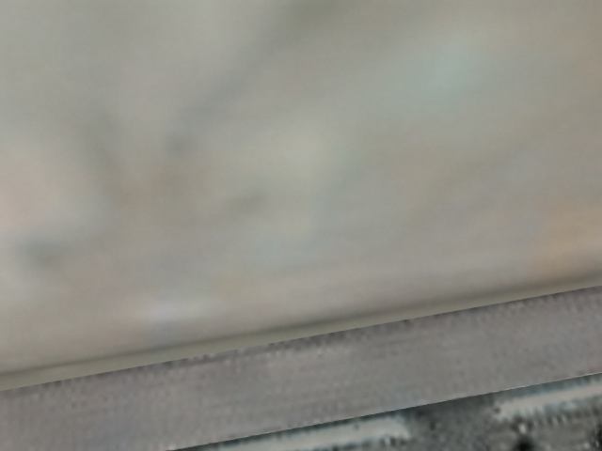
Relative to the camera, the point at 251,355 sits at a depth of 0.089 metres.
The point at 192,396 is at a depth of 0.087 metres.
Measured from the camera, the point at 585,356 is 0.087 metres away.
